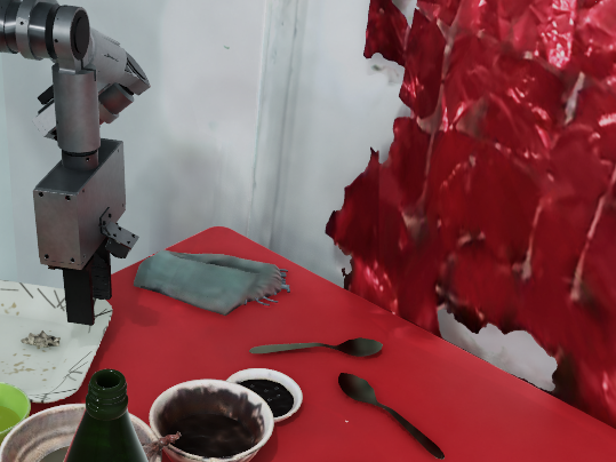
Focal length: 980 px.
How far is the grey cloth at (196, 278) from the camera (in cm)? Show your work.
Physical size ≈ 18.0 cm
Edges: (138, 267), (274, 295)
Apparent size = √((274 - 138)² + (295 - 267)²) = 139 px
Distance from the camera = focal length × physical size / apparent size = 980 × 18.0 / 139 = 126.9 cm
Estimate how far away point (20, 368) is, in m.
1.086
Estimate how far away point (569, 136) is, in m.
1.024
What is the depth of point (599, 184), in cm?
102.7
